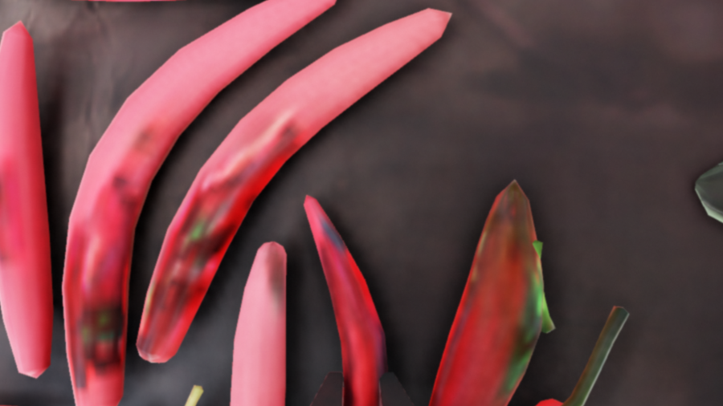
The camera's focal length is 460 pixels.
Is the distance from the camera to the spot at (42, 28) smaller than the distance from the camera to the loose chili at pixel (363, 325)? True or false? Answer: False
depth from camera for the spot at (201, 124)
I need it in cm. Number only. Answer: 14.5
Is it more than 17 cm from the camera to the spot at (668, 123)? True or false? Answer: False
